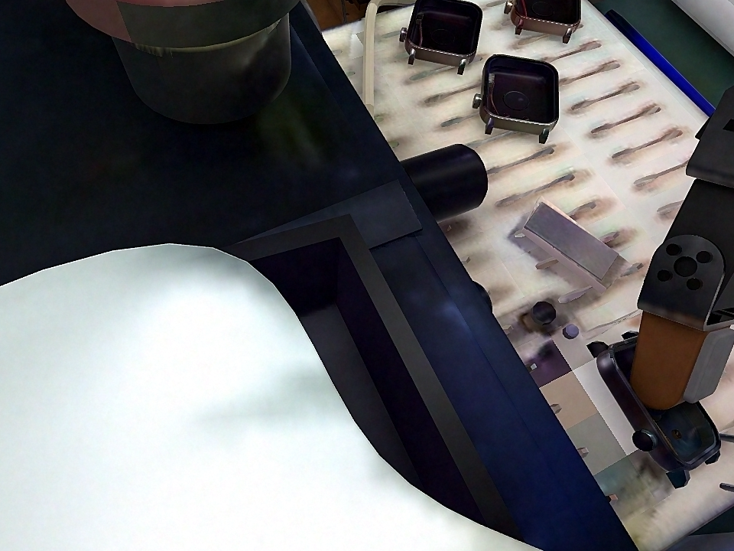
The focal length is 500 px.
(1) How far into the scene is the watch case @ (x=686, y=444), counting from the camera?
Options: 28.7 cm | 46.3 cm | 11.0 cm | 17.8 cm
Solution: 17.8 cm
(2) Could you figure out which of the small grey block @ (x=599, y=260) and the spot at (x=199, y=139) is farther away?
Options: the small grey block @ (x=599, y=260) | the spot at (x=199, y=139)
Solution: the small grey block @ (x=599, y=260)
(3) Work out whether the spot at (x=463, y=80) or the spot at (x=123, y=383) is the more distant one.
Options: the spot at (x=123, y=383) | the spot at (x=463, y=80)
Solution: the spot at (x=463, y=80)
(4) What distance separates the spot at (x=660, y=540) from the camera?
Options: 16.8 cm | 34.9 cm
Solution: 16.8 cm
